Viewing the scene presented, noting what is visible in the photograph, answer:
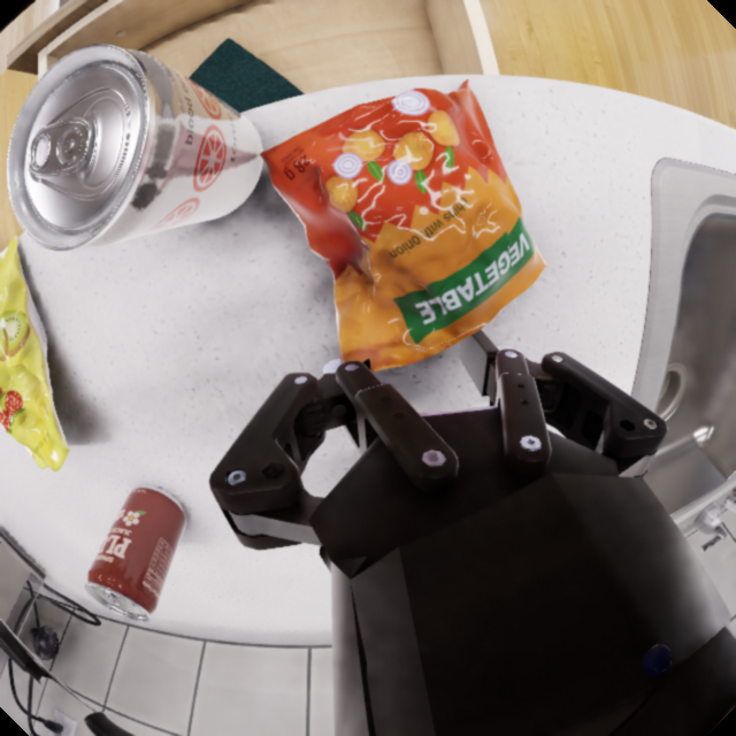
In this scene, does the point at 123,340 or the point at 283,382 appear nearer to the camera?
the point at 283,382

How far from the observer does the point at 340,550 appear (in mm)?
65

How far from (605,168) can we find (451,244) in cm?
13.0

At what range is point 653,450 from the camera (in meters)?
0.08

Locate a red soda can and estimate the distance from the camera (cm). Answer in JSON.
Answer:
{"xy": [136, 543], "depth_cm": 18.5}

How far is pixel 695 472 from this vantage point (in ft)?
1.24

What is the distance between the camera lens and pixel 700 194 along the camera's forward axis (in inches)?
5.48

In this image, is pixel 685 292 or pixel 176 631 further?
pixel 176 631

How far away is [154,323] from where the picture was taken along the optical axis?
6.94 inches

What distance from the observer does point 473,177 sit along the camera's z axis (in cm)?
11.1

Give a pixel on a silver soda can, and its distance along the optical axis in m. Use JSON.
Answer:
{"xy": [106, 159], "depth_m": 0.053}

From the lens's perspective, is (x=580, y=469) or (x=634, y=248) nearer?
(x=580, y=469)

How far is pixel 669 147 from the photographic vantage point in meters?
0.13

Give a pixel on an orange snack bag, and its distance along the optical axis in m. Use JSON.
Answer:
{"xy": [447, 252], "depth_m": 0.120}

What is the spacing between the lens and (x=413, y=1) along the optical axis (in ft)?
0.62

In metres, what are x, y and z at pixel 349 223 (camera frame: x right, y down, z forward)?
(-0.007, -0.056, 0.126)

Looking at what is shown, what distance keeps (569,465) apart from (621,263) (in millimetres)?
169

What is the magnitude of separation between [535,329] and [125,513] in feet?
1.04

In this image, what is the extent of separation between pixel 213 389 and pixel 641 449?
21.5cm

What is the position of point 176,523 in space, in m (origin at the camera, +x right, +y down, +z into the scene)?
(-0.154, 0.125, 0.228)
